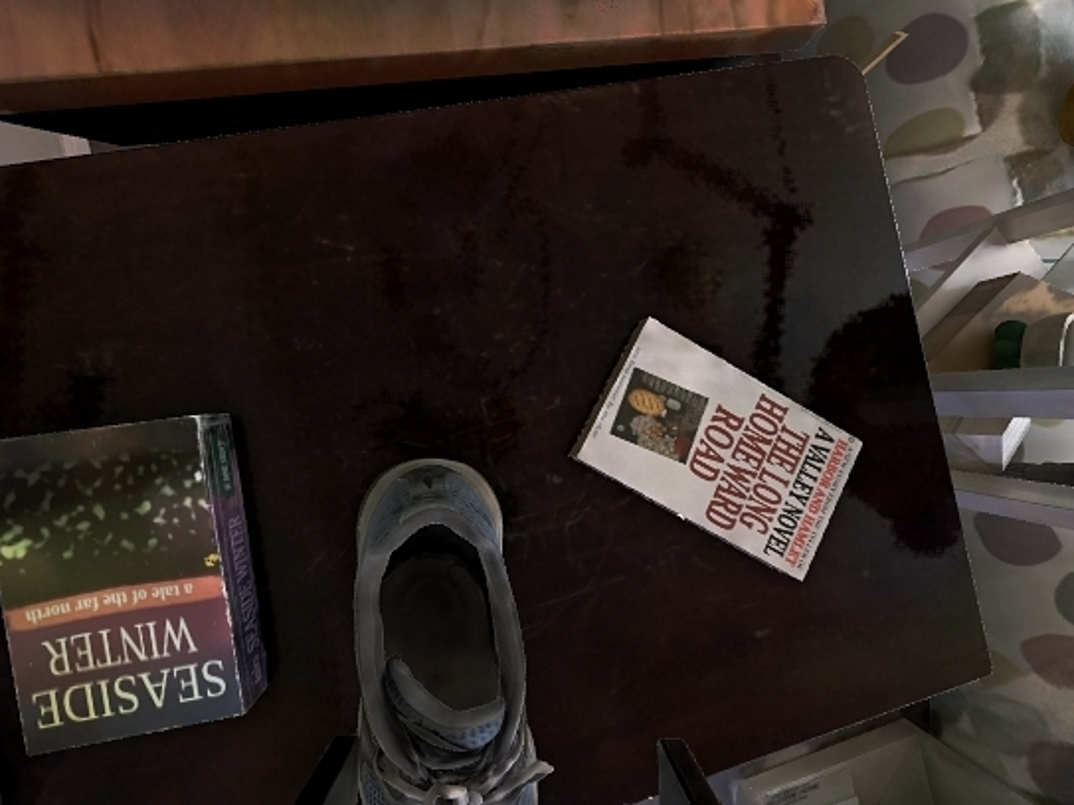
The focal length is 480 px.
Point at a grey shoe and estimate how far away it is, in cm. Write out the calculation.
Location: (434, 707)
Edges: (358, 677), (525, 673)
Span in the image = sqrt((525 - 358)**2 + (677 - 673)**2) = 167 px
Actual span ~ 7.3 cm
Depth = focal length * actual span / span in the image = 480 * 7.3 / 167 = 21.0 cm
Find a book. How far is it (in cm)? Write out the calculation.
Location: (161, 598)
Edges: (101, 427), (152, 731)
Span in the image = sqrt((152 - 101)**2 + (731 - 427)**2) = 308 px
Actual span ~ 16.6 cm
Depth = focal length * actual span / span in the image = 480 * 16.6 / 308 = 25.9 cm
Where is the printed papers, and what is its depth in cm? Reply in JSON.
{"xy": [837, 784], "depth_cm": 108.5}
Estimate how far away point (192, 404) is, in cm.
28.9
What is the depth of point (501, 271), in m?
0.317
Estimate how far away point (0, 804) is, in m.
0.264
